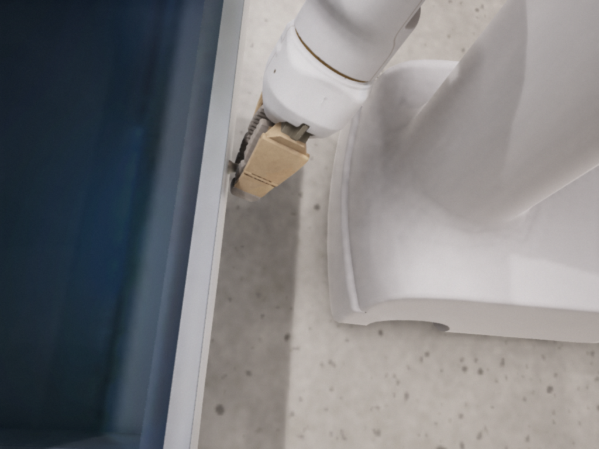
3D distance between the surface at [338, 194] and the surface at [206, 259]	42.7 centimetres.
the surface at [338, 194] depth value	77.6 centimetres.
deeper of the surface at [27, 21] and the surface at [350, 67]	The surface at [27, 21].
